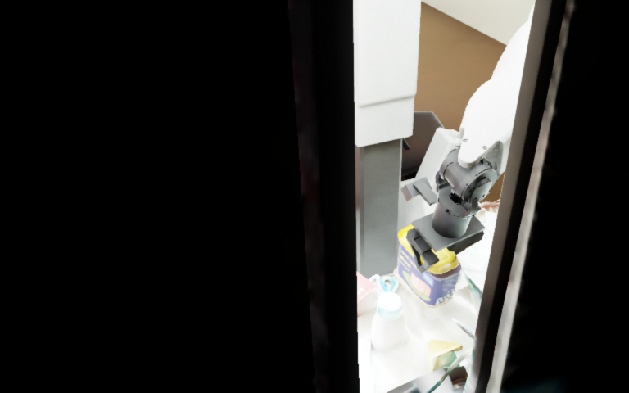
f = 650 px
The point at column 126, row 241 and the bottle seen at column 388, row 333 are 67.2 centimeters apart.
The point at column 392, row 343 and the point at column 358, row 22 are 72.8 centimeters apart.
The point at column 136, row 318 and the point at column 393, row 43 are 110.0 centimeters apart.
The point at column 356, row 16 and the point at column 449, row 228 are 64.2 centimeters apart.
